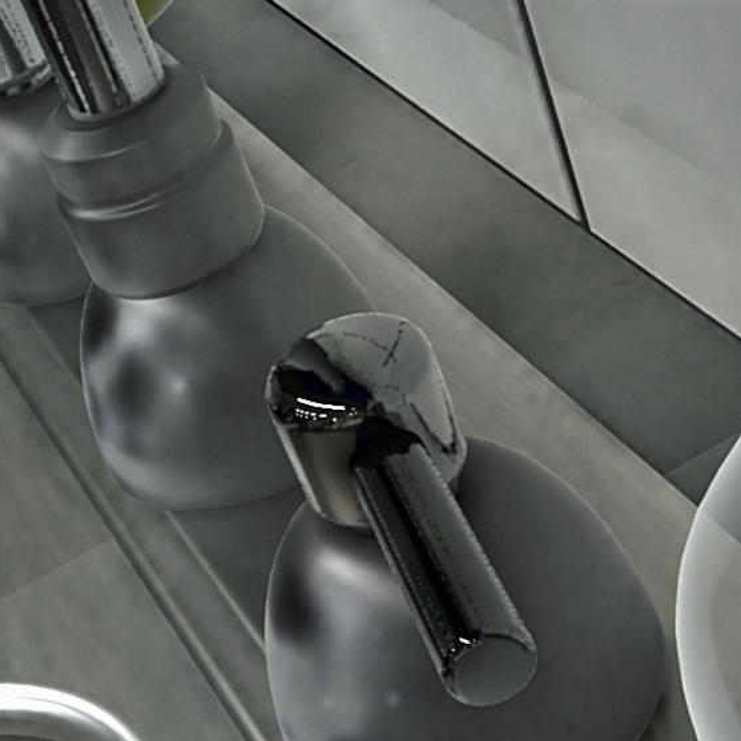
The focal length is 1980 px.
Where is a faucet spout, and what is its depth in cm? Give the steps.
Pixel: (95, 35)
Endpoints: (49, 66), (144, 24)
Span in the image = √((144 - 49)² + (66 - 24)²) = 104 px
Actual span ≈ 1.8 cm
Depth = focal length · actual span / span in the image = 1980 · 1.8 / 104 = 34.3 cm
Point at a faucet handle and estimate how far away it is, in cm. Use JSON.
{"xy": [386, 377], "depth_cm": 26.0}
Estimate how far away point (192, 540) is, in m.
0.359
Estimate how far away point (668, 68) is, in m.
0.324
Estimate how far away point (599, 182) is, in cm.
38.0
